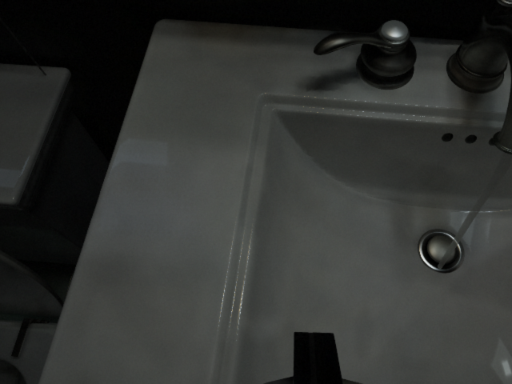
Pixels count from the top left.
Forward distance along the gripper's pointing direction, fingertips to the faucet handle seen at 393,30? Report lengths in m. A rough figure will do. 0.31 m
how much do we shift the wrist sideways to center the fingers on pixel 438,22
Report lengths in m. A rough figure will do. 0.15 m right
By how much, and which way, is the running water seen at 480,202 off to the side of the gripper? Report lengths in m. A rough figure will do. 0.18 m right
In the wrist camera image, what side-to-side and up-down translation aligns the tool tip with the faucet handle seen at 393,30? Report lengths in m. A rough figure will do. 0.09 m right / 0.18 m up
Is pixel 401,4 less than 0.5 m away from the gripper tips or not? yes
For alignment with pixel 346,8, is a rightward move of the end effector required? yes
how far is the running water seen at 480,202 in front of gripper along the direction its pointing
Report lengths in m. A rough figure will do. 0.29 m
